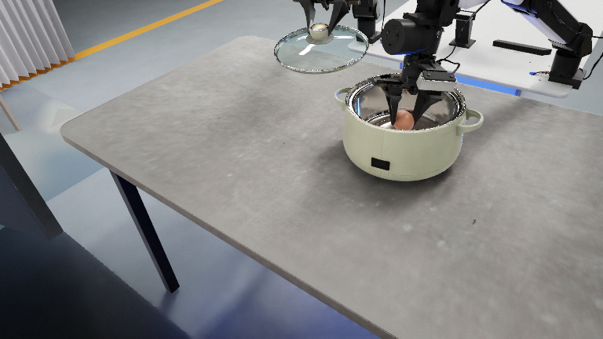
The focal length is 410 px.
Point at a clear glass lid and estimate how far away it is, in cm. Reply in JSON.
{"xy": [349, 41], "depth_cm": 98.5}
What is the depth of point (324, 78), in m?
1.224
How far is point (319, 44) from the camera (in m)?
0.975
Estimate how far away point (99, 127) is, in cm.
109.9
